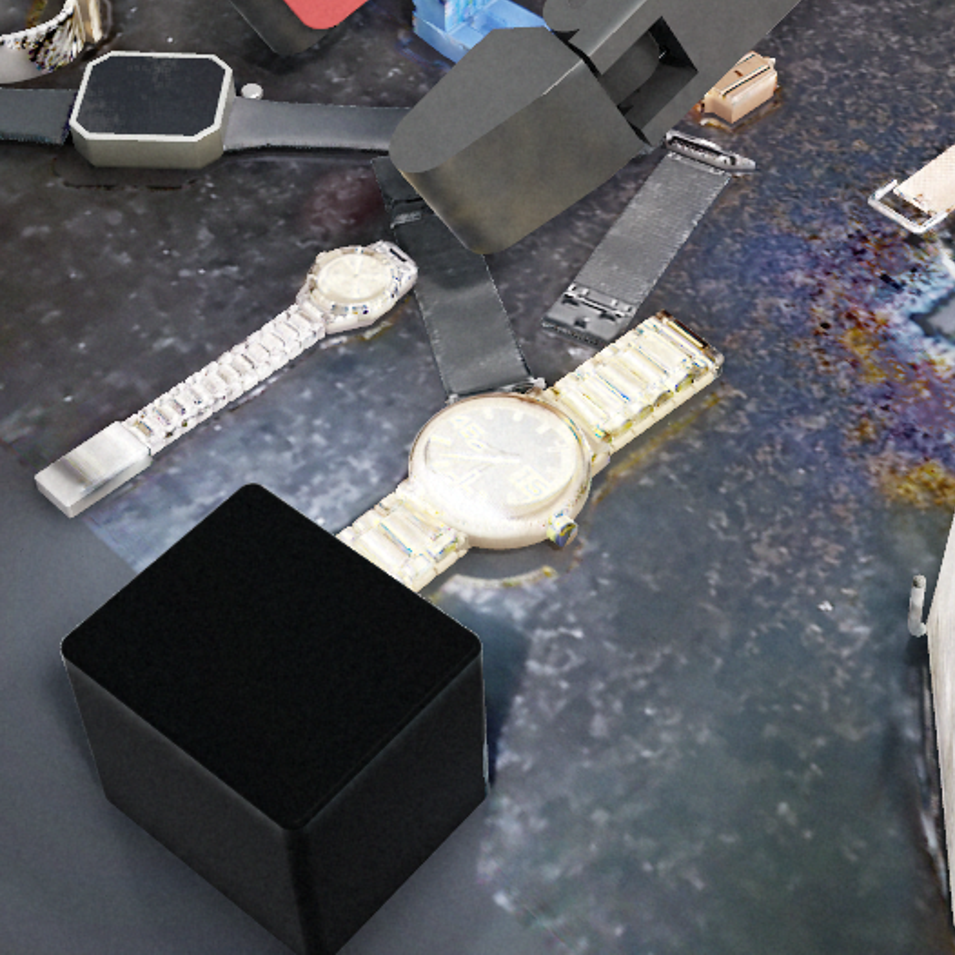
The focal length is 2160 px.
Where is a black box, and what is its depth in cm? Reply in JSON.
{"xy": [376, 756], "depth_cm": 45.8}
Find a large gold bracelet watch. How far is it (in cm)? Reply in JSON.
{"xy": [541, 462], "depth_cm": 57.7}
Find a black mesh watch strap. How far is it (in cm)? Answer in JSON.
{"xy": [689, 196], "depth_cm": 65.8}
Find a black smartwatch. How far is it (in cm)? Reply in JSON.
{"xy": [111, 122], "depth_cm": 66.1}
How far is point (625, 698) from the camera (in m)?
0.542
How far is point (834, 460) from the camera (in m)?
0.593
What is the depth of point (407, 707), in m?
0.464
